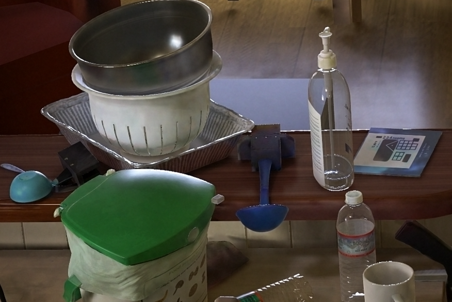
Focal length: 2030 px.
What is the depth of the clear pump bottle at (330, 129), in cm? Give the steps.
Physical size ≈ 20.8 cm
Opposite edges: (327, 69), (334, 190)
Size in the image = √((334 − 327)² + (190 − 69)²) = 121 px
Depth = focal length × physical size / size in the image = 2030 × 20.8 / 121 = 349.0 cm
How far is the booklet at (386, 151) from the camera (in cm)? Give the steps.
Physical size ≈ 13.0 cm
Opposite edges: (358, 150), (431, 154)
Size in the image = √((431 − 358)² + (154 − 150)²) = 73 px
Depth = focal length × physical size / size in the image = 2030 × 13.0 / 73 = 361.5 cm
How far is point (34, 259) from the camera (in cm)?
363.2
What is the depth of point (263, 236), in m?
3.665
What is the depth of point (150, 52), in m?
3.678
